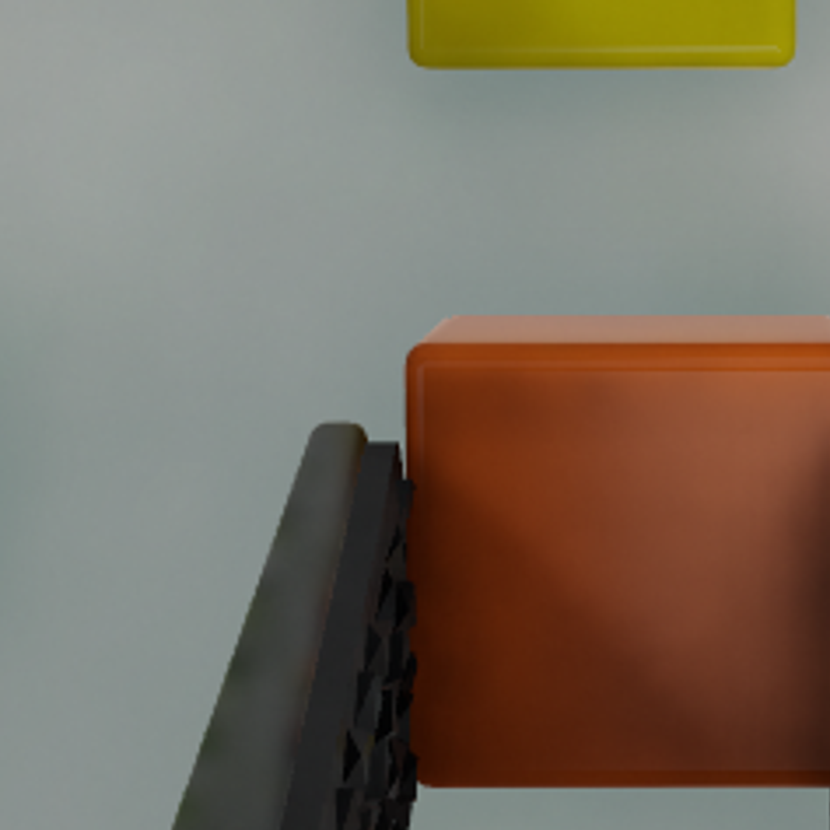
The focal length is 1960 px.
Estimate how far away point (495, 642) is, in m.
0.12
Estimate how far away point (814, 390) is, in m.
0.12
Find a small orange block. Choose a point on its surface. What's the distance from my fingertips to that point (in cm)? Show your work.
Where the fingertips would meet: at (634, 564), depth ≈ 12.9 cm
Small orange block: at (544, 590), depth ≈ 12.4 cm
Forward = object depth - fingertip depth = 12.4 - 12.9 = -0.5 cm
Right of the fingertips ≈ -0.5 cm
Down from the fingertips ≈ 0.1 cm
Total distance = √(forward² + right² + down²) = √((-0.5)² + (-0.5)² + 0.1²) = 0.7 cm
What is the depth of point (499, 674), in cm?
12.4
